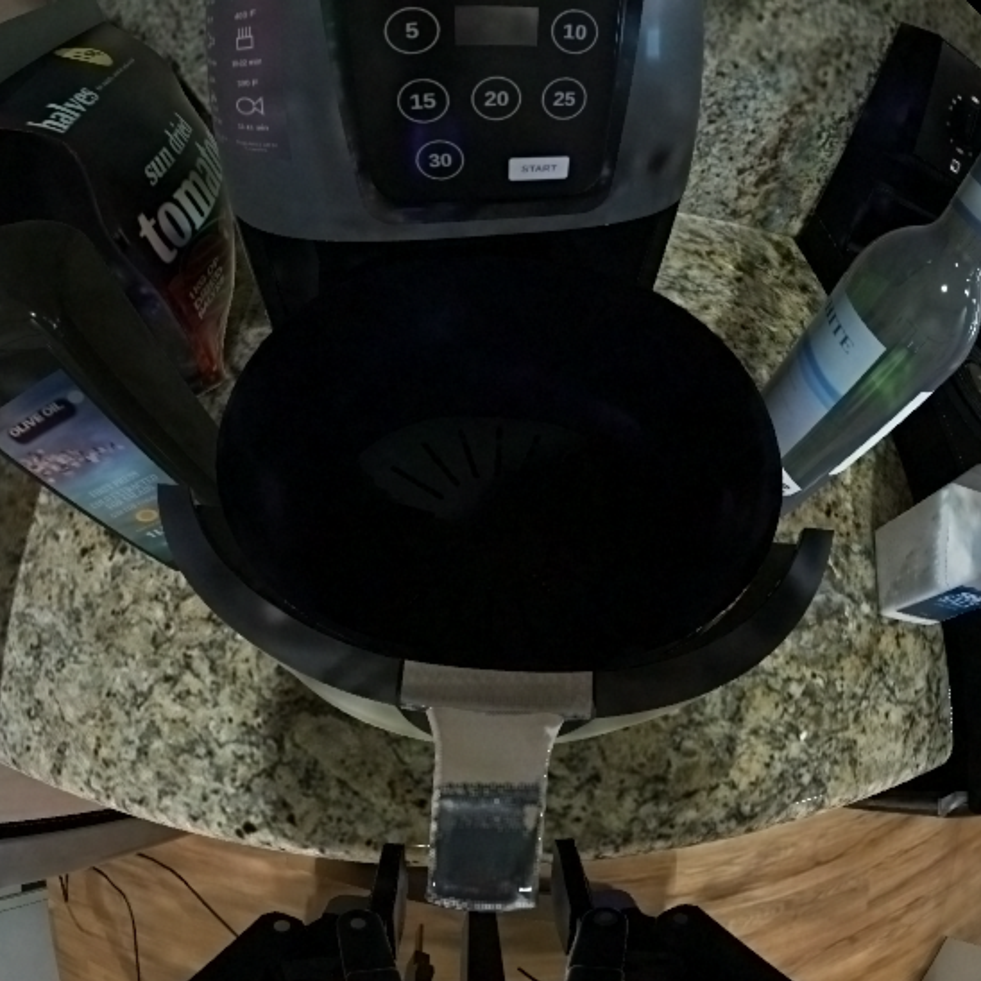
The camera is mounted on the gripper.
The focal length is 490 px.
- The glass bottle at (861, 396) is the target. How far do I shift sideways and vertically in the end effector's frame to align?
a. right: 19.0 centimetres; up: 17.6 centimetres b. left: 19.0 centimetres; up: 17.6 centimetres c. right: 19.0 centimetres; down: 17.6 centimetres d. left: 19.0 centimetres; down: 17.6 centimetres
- a
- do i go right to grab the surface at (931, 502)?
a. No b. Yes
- b
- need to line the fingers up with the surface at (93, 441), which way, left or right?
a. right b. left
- b
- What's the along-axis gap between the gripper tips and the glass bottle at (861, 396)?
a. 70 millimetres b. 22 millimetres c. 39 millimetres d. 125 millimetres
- c
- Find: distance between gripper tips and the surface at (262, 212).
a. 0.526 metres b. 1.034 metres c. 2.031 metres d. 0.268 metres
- d
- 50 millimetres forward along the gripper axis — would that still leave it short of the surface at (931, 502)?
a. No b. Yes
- b
